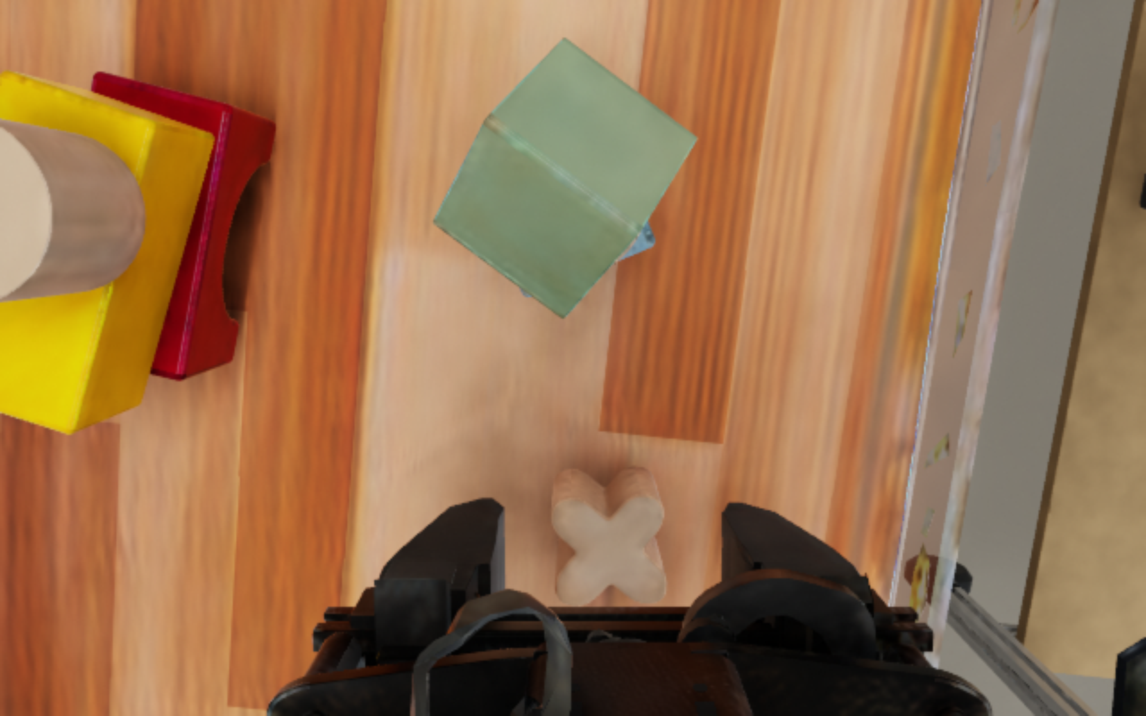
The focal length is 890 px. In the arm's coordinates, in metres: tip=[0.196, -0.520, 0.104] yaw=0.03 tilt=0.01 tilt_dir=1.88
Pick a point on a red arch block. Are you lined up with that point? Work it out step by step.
Red arch block: at (240, 147)
Where the gripper would land: (608, 532)
Gap right in the picture ≈ -0.081 m
Gap up in the picture ≈ 0.086 m
Picture right, in the arm's axes = (cos(yaw), sin(yaw)) = (cos(0.03), sin(0.03)) = (1.000, 0.030)
Picture up, in the arm's axes = (-sin(yaw), cos(yaw)) = (-0.030, 1.000)
Move = gap right × picture right + gap up × picture up = -0.081 × (1.000, 0.030) + 0.086 × (-0.030, 1.000) = (-0.084, 0.084) m
New position = tip + move = (0.196, -0.520) + (-0.084, 0.084) = (0.112, -0.436) m
Distance to move = √((-0.084)² + 0.084²) = 0.119 m
Lined up (within 0.02 m)? 0.119 ≥ 0.02, so no
